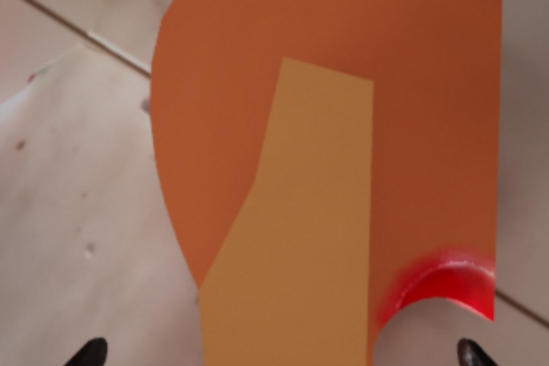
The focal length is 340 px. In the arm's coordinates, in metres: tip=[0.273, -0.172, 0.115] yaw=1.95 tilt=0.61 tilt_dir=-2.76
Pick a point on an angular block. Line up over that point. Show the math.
Angular block: pixel (308, 362)
Where the gripper would land: (283, 294)
Error right in the picture: about 0.010 m
Error up in the picture: about -0.024 m
Picture right, in the arm's axes = (cos(yaw), sin(yaw)) = (cos(1.95), sin(1.95)) = (-0.370, 0.929)
Picture up, in the arm's axes = (-sin(yaw), cos(yaw)) = (-0.929, -0.370)
Move = error right * picture right + error up * picture up = 0.010 * (-0.370, 0.929) + (-0.024) * (-0.929, -0.370) = (0.019, 0.018) m
New position = tip + move = (0.273, -0.172) + (0.019, 0.018) = (0.292, -0.154) m
Length of the move = sqrt(0.019^2 + 0.018^2) = 0.026 m
Already lined up (within 0.02 m)? 0.026 >= 0.02, so no
